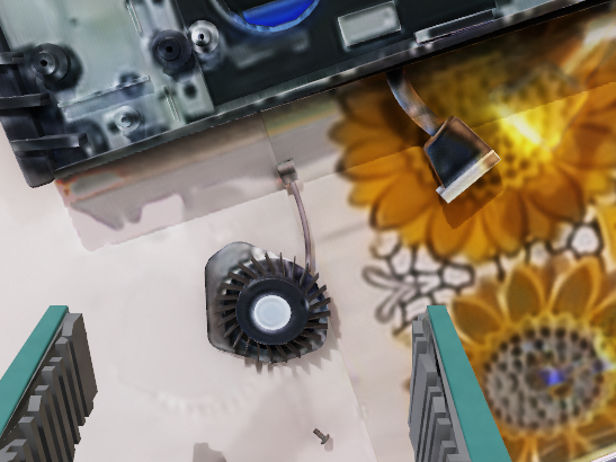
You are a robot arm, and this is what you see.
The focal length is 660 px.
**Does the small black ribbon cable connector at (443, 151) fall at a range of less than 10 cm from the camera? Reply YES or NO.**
NO

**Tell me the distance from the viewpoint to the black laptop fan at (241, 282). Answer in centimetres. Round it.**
18 cm

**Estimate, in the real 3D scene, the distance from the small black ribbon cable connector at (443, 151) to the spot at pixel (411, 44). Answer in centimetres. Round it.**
3 cm

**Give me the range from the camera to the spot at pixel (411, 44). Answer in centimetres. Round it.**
16 cm

